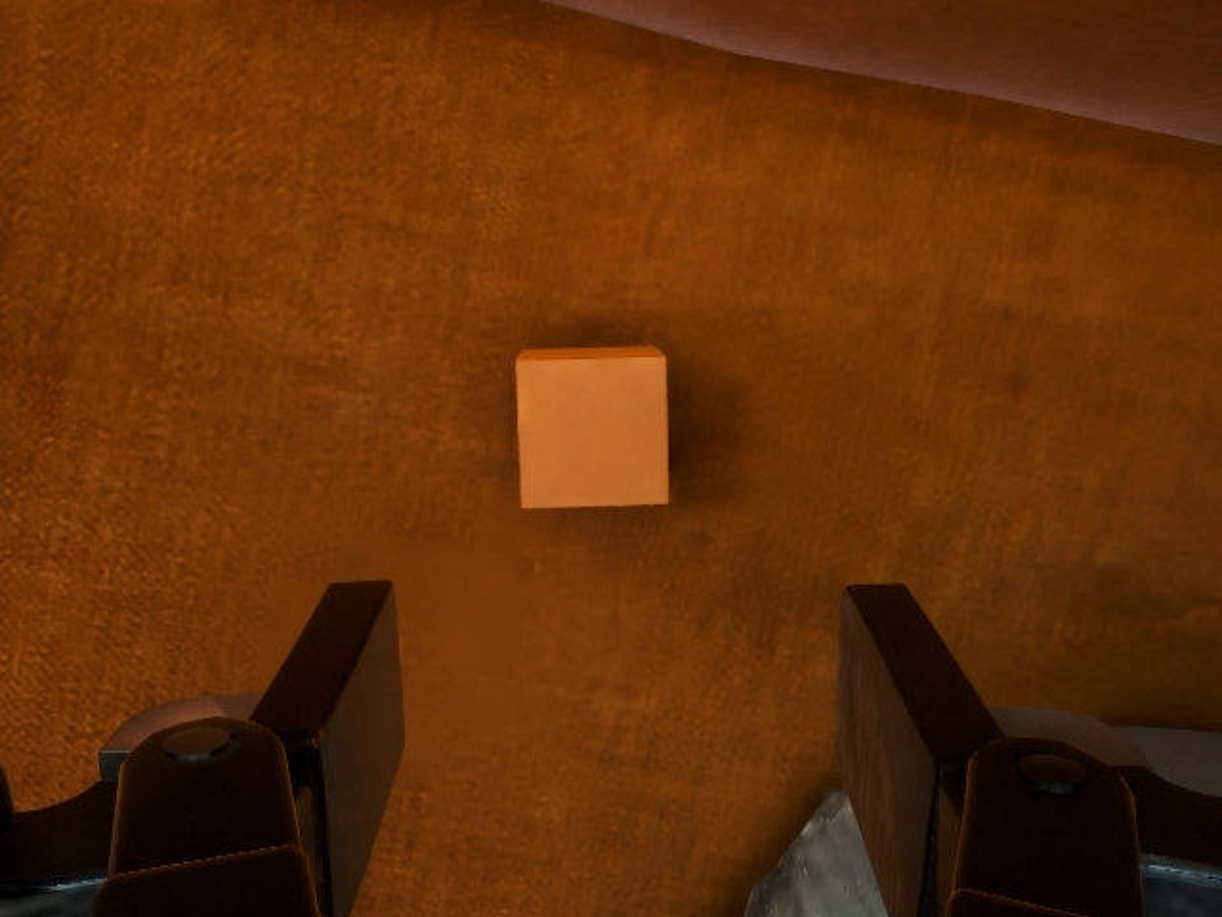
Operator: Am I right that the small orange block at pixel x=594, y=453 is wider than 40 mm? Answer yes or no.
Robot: no
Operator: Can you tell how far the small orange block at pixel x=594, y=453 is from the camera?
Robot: 0.201 m
